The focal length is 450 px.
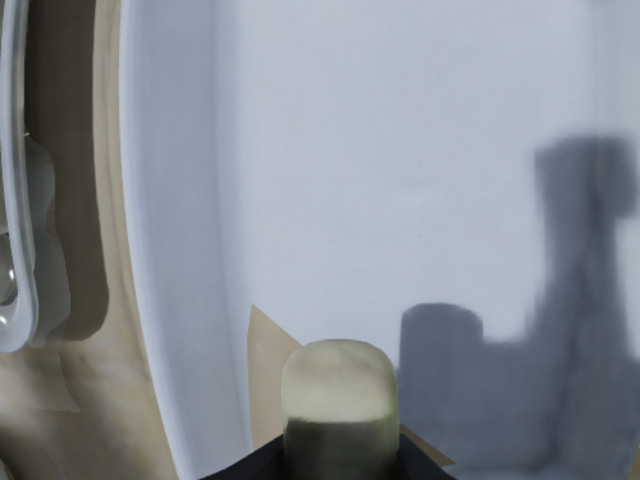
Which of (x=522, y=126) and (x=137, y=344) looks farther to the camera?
(x=137, y=344)

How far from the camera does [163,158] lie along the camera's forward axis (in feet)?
0.418

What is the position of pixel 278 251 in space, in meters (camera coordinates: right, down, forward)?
(-0.014, 0.004, 0.150)

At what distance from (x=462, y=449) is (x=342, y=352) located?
0.109m

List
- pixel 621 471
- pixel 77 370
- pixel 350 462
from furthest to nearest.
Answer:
1. pixel 77 370
2. pixel 621 471
3. pixel 350 462

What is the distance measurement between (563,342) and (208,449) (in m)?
0.137

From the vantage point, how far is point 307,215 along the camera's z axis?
0.481 ft

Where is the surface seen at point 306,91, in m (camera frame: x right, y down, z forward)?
(-0.005, -0.047, 0.138)

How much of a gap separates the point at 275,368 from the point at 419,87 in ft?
0.355

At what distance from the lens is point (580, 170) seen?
132mm

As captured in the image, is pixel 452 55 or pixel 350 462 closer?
pixel 350 462

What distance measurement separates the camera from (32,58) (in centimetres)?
14.6

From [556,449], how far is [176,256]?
0.164m

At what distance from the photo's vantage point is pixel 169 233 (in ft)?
0.435

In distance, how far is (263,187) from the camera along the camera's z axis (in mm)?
146

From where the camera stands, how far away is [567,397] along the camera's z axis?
149 millimetres

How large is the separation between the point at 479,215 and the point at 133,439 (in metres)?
0.167

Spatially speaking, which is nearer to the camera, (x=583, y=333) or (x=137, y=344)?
(x=583, y=333)

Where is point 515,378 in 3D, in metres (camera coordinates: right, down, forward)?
(0.072, 0.051, 0.151)

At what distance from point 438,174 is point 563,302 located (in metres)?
0.065

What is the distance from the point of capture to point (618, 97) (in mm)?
119

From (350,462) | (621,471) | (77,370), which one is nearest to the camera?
(350,462)

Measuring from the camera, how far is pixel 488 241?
0.463 ft
